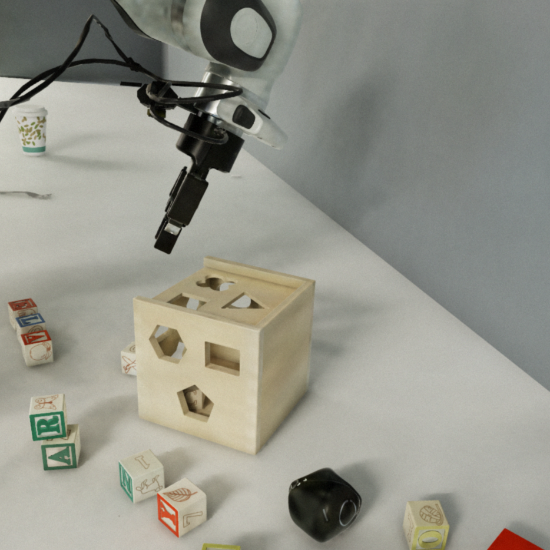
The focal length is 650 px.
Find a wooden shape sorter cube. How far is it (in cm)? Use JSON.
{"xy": [245, 380], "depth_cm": 62.2}
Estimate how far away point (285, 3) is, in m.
0.768
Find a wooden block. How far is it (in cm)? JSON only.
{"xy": [185, 509], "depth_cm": 53.8}
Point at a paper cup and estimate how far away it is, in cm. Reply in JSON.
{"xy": [32, 143], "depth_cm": 169.2}
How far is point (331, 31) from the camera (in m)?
1.309
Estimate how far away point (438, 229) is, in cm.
100.7
